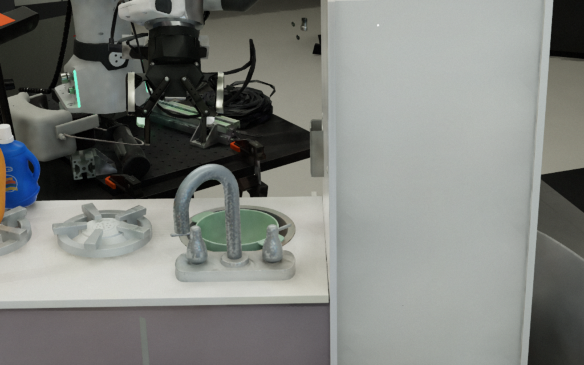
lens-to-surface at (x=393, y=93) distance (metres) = 1.41
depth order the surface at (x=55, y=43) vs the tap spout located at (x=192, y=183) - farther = surface at (x=55, y=43)
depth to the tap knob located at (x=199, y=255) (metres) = 1.55
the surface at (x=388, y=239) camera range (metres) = 1.48
